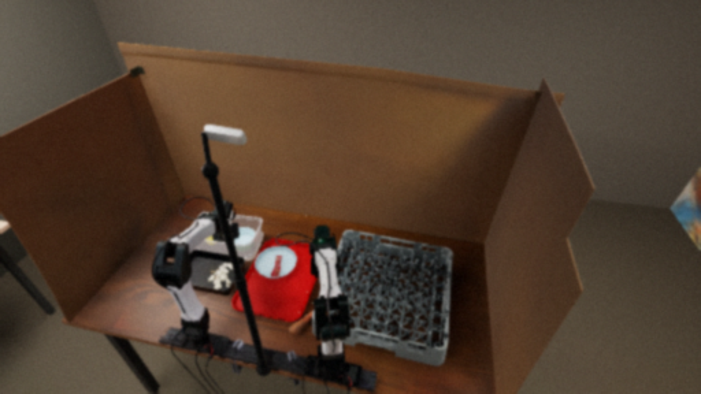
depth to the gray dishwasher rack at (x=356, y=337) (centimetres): 134
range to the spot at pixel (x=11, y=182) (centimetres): 118
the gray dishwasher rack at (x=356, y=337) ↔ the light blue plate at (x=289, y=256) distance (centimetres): 53
